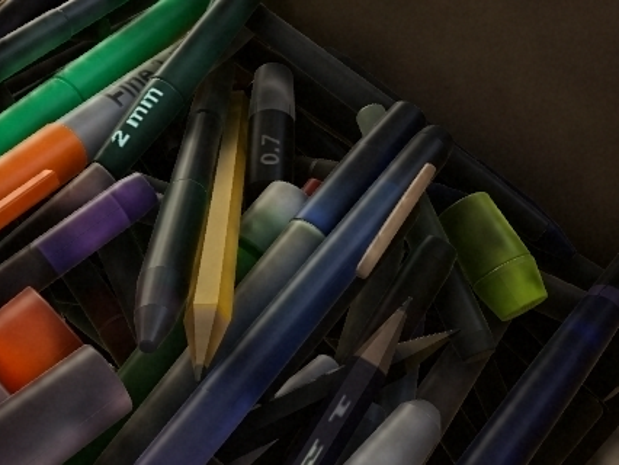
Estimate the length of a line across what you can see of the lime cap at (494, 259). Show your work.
Real size ≈ 2.6 cm
Edge pixels: (459, 200), (525, 311)
Size in the image = √((525 - 459)² + (311 - 200)²) = 129 px
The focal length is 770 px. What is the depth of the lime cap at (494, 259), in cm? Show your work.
Distance = focal length · real size / size in the image = 770 · 2.6 / 129 = 15.5 cm
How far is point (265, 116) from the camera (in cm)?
19.0
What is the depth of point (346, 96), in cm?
18.9
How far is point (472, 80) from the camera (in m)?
0.197
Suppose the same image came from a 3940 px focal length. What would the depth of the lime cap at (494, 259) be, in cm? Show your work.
Distance = focal length · real size / size in the image = 3940 · 2.6 / 129 = 79.4 cm
